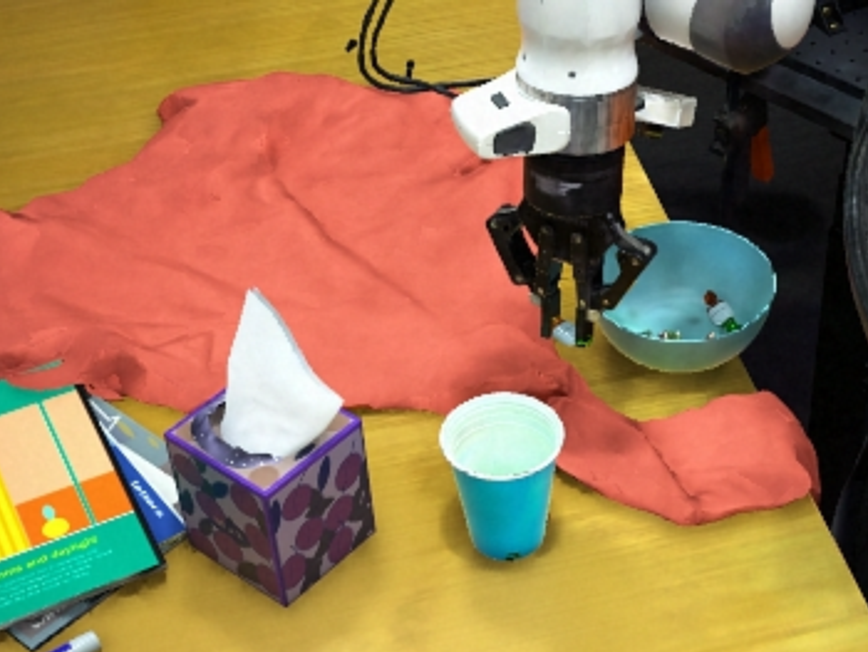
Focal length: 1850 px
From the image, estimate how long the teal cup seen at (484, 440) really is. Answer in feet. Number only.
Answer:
0.4
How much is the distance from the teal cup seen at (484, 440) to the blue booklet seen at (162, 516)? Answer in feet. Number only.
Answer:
0.9
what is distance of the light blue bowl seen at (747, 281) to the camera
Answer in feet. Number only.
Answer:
5.6
